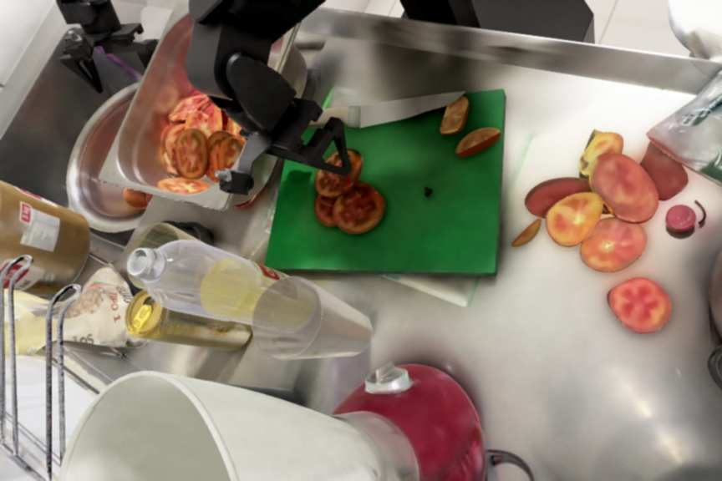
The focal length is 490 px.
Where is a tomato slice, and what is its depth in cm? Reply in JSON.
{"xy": [616, 247], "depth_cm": 54.5}
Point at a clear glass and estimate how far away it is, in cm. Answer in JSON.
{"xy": [286, 330], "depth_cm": 55.7}
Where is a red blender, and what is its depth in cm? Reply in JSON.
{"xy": [439, 422], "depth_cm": 45.9}
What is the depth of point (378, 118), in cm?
68.6
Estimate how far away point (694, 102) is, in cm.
54.9
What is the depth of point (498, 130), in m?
0.613
